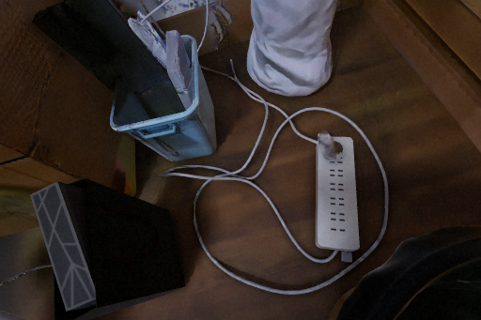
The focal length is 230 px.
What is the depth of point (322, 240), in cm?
37.9
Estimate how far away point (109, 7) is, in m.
0.353
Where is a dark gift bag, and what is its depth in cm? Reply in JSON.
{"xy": [135, 245], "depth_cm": 32.4}
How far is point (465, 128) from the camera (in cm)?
43.4
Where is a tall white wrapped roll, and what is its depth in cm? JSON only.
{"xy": [292, 22], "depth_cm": 37.4}
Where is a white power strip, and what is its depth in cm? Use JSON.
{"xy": [334, 187], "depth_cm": 41.0}
